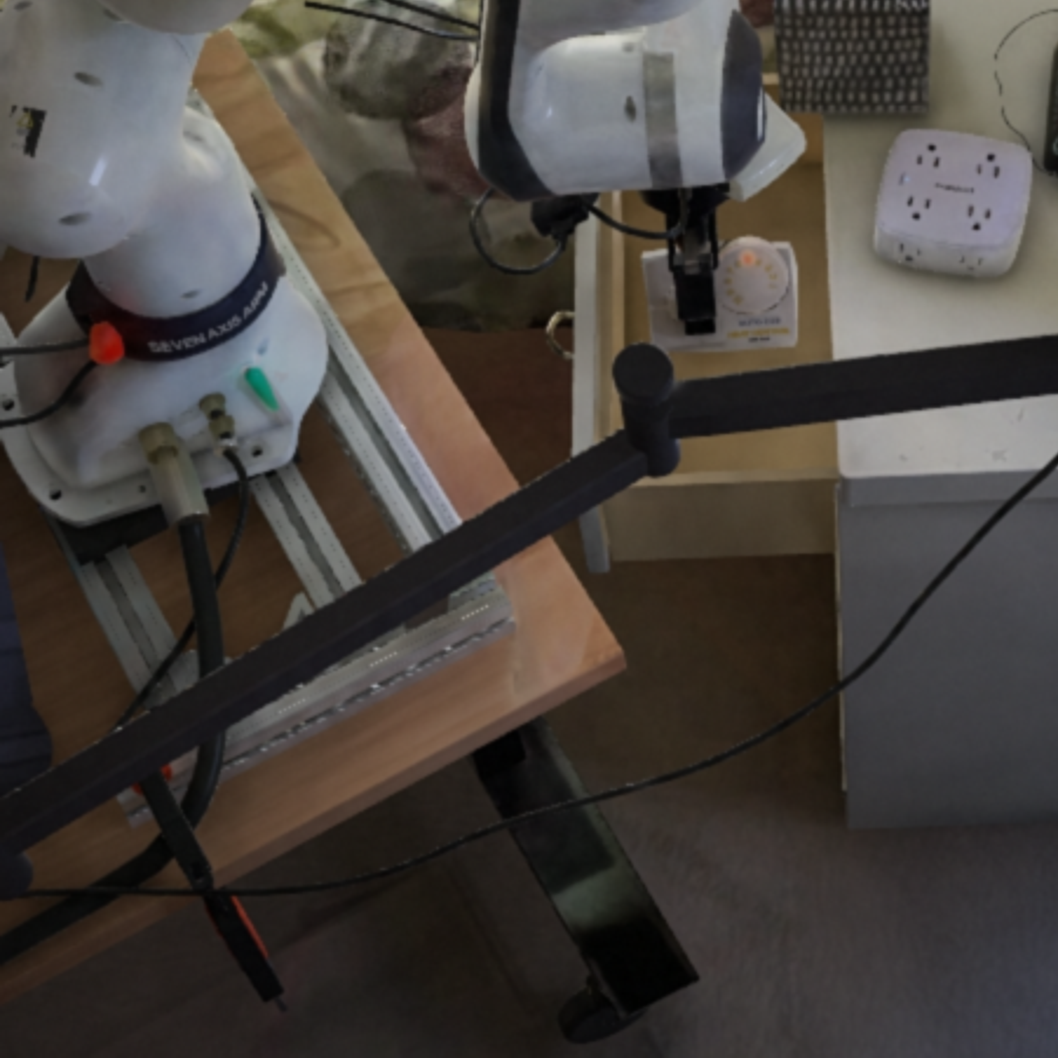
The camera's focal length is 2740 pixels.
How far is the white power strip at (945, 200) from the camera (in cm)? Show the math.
Actual size ≈ 10.8 cm
Edge pixels: (880, 190), (1024, 214)
Size in pixels = √((1024 − 880)² + (214 − 190)²) = 146 px
Distance = focal length × actual size / size in pixels = 2740 × 10.8 / 146 = 202.7 cm
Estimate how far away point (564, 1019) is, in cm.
240.8
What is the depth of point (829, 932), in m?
2.50
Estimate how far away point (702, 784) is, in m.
2.58
